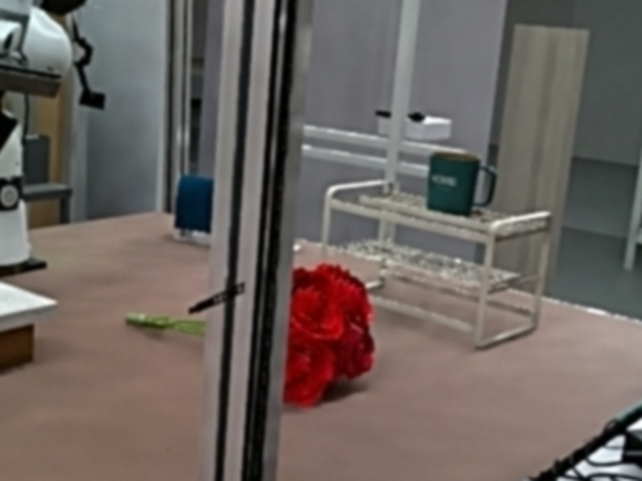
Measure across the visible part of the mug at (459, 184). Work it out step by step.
True size ≈ 10.4 cm
Edge pixels: (427, 182), (495, 188)
Apparent size = √((495 − 427)² + (188 − 182)²) = 68 px
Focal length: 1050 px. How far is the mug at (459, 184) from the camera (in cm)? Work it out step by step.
Distance = focal length × true size ÷ apparent size = 1050 × 10.4 ÷ 68 = 160.6 cm
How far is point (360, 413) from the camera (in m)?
1.23
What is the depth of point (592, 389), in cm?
138.4
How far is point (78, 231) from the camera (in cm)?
205.8
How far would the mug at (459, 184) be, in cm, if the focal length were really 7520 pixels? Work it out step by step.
Distance = focal length × true size ÷ apparent size = 7520 × 10.4 ÷ 68 = 1150.1 cm
